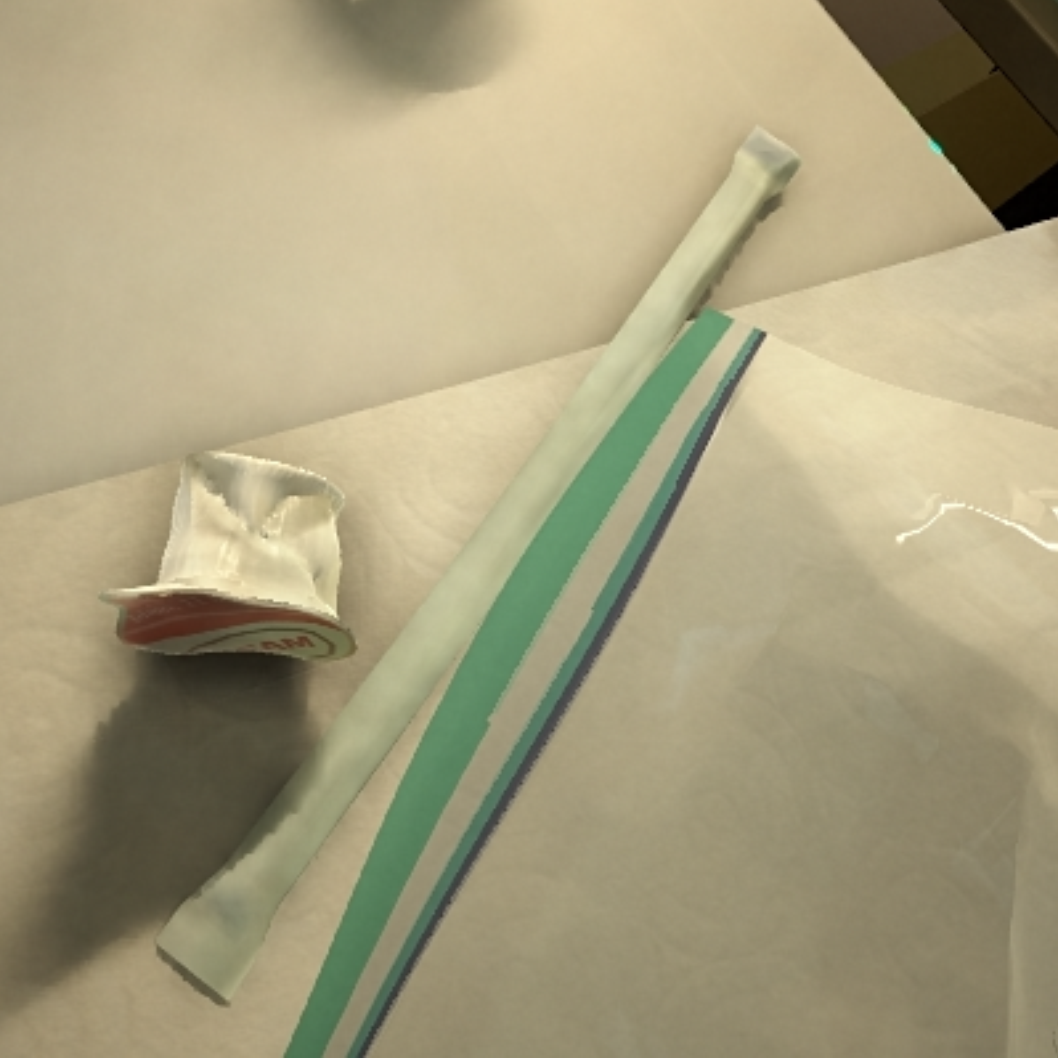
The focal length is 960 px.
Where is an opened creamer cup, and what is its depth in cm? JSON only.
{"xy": [229, 563], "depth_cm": 13.5}
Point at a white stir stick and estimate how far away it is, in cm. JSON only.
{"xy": [197, 937], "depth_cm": 14.3}
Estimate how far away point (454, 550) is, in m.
0.18
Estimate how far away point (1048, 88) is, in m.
0.46
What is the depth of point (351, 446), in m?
0.18
